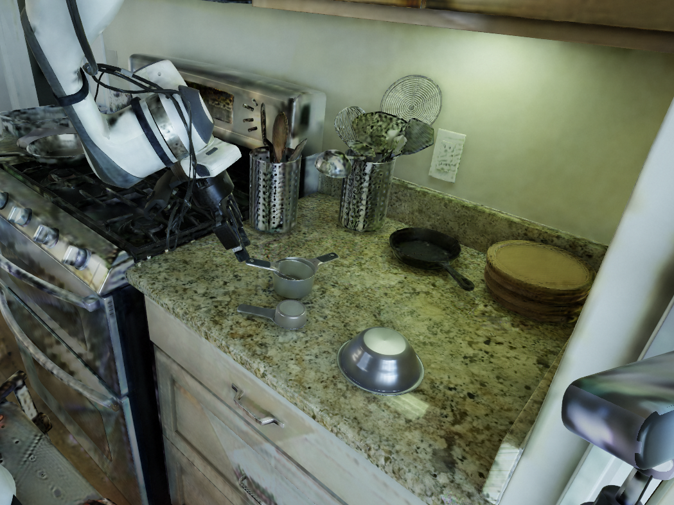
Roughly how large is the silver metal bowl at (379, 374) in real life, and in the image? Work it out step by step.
True span ~ 11.3 cm
Edges: (358, 333), (400, 395)
Apparent span = sqrt((400 - 358)**2 + (395 - 333)**2) = 75 px
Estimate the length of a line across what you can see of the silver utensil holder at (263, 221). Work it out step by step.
True span ~ 11.7 cm
Edges: (249, 189), (298, 190)
Apparent span = sqrt((298 - 249)**2 + (190 - 189)**2) = 49 px
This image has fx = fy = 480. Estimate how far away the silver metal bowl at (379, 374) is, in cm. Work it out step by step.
Distance from the camera = focal length * true span / apparent span = 480 * 11.3 / 75 = 72.3 cm
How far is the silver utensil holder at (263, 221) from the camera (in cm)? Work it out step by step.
Distance from the camera = focal length * true span / apparent span = 480 * 11.7 / 49 = 114.6 cm
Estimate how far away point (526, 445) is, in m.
0.517
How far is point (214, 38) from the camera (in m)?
1.502
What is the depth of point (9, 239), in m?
1.292
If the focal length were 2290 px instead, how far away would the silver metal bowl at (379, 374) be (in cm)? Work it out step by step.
Distance from the camera = focal length * true span / apparent span = 2290 * 11.3 / 75 = 345.0 cm
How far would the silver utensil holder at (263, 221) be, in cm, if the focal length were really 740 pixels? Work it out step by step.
Distance from the camera = focal length * true span / apparent span = 740 * 11.7 / 49 = 176.7 cm
